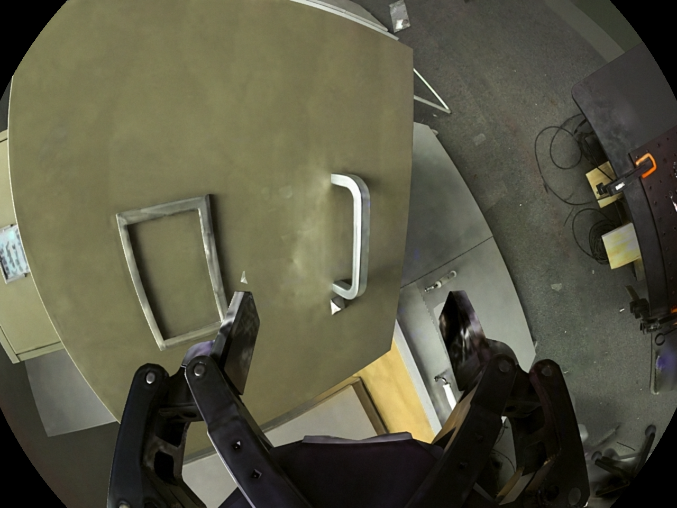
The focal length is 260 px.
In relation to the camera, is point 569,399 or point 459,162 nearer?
point 569,399

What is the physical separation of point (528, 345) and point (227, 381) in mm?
1214

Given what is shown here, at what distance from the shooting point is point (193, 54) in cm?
9.1

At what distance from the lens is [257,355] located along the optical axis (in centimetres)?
18.0

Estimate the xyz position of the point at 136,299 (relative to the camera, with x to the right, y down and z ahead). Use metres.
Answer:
(-0.115, 0.026, 0.113)

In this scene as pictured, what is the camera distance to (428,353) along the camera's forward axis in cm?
54.9

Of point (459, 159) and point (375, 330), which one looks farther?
point (459, 159)

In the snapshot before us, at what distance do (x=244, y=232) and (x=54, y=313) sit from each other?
13.4 centimetres

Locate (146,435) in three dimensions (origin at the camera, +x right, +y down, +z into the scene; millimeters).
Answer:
(-56, 53, 46)

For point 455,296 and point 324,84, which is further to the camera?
point 324,84

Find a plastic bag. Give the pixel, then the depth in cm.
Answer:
(401, 19), 104.2 cm

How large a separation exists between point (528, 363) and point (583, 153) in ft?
2.919

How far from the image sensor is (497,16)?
65.8cm

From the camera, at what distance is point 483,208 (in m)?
1.086

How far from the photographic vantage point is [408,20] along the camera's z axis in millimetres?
1016

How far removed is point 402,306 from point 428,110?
111.8cm

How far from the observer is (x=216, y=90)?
10.8 centimetres

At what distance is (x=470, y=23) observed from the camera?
2.542 feet
